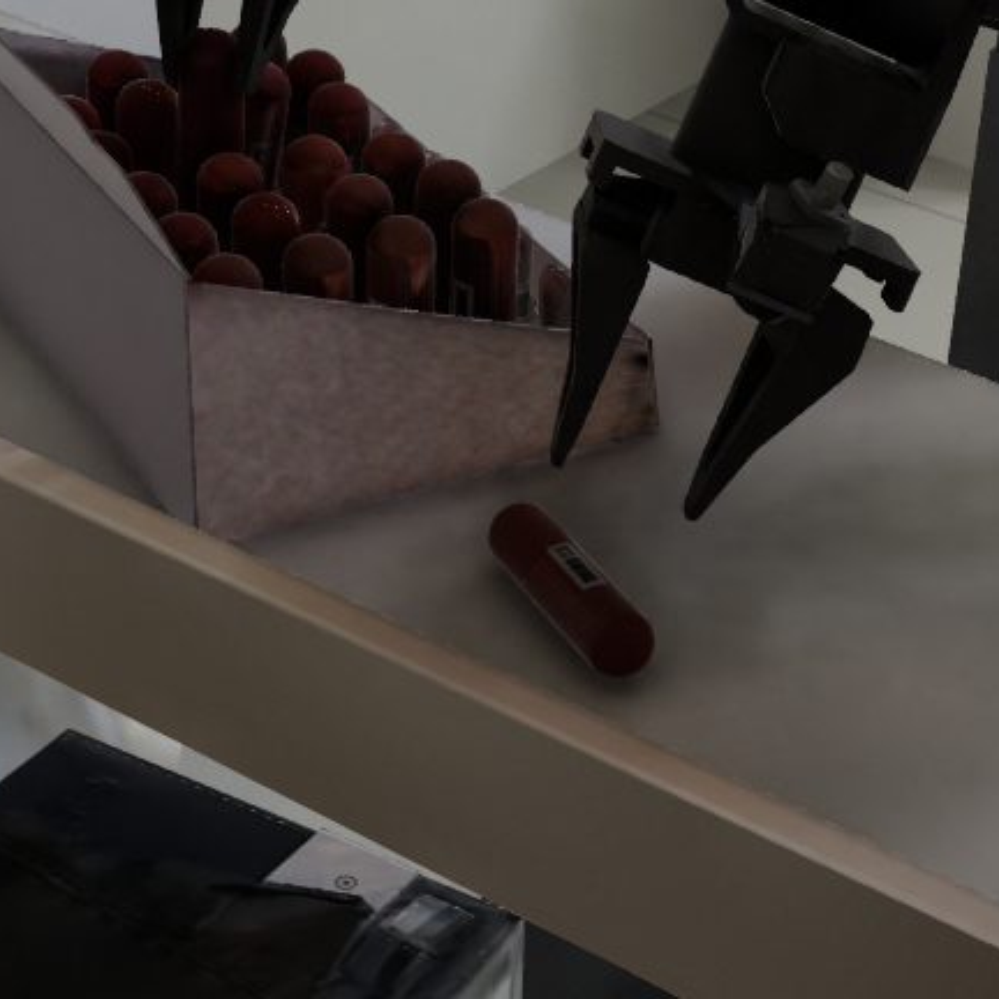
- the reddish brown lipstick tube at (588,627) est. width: 0.8 inches
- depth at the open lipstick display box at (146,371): 32.8 inches
